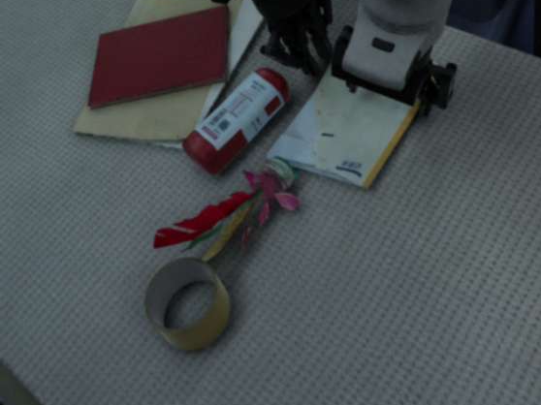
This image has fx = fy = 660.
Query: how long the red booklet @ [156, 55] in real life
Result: About 0.213 metres.
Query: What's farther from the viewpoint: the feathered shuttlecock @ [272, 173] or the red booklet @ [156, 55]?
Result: The red booklet, it's more distant.
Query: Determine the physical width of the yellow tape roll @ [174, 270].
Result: Probably around 0.083 metres.
